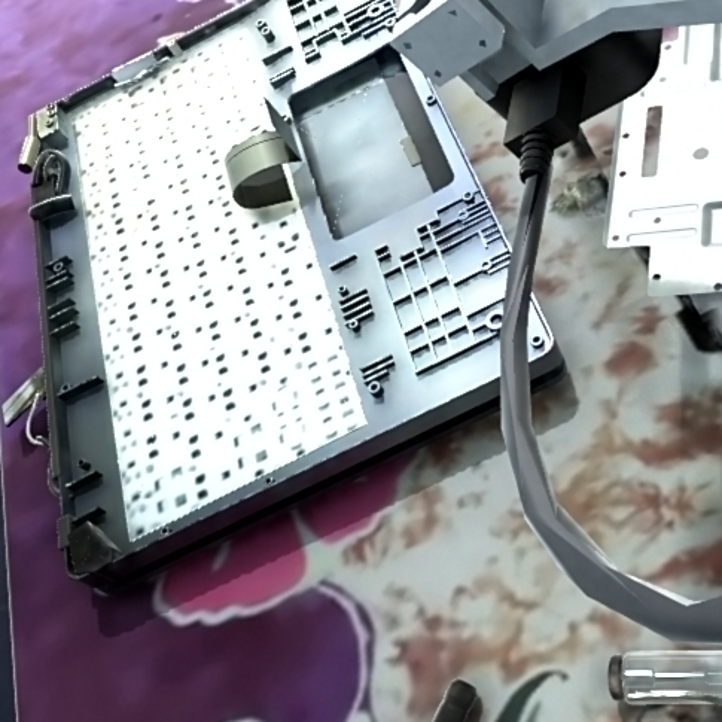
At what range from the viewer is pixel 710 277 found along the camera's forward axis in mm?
262

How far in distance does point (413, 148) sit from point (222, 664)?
24.5 cm

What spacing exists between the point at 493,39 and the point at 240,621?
0.808ft

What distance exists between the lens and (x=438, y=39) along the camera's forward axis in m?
0.192

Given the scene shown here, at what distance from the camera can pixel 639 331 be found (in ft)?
1.123

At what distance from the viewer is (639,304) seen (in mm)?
349

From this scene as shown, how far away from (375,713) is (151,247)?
253mm

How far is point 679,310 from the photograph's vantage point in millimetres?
339

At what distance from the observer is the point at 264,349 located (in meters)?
0.395

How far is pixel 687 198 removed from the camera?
28.2 centimetres

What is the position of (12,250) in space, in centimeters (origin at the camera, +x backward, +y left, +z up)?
(-54.0, 18.6, 5.8)

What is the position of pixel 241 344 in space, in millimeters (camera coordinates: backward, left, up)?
(-402, 49, 6)

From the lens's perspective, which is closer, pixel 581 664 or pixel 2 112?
pixel 581 664

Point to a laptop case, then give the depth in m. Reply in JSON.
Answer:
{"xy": [240, 366], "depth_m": 0.395}

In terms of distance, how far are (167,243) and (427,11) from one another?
0.289 m

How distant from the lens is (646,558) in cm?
29.5
